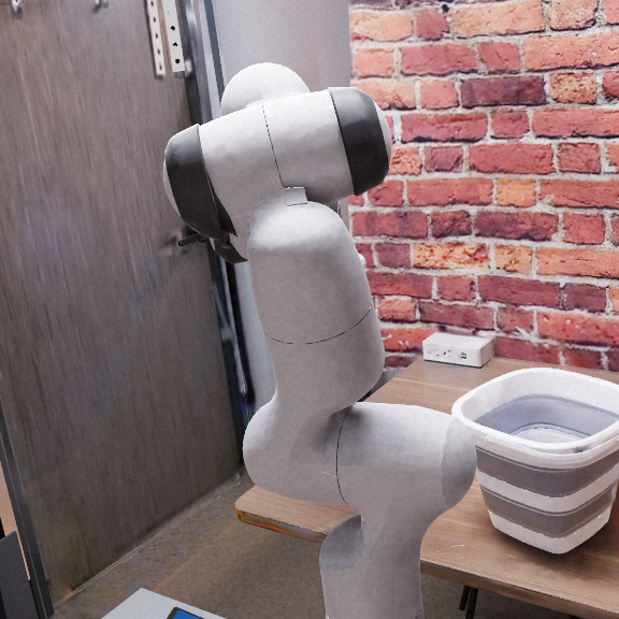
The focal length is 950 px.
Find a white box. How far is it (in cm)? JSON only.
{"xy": [475, 354], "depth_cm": 203.8}
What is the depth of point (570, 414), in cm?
149.5
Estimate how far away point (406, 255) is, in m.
2.124
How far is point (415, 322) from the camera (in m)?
2.185
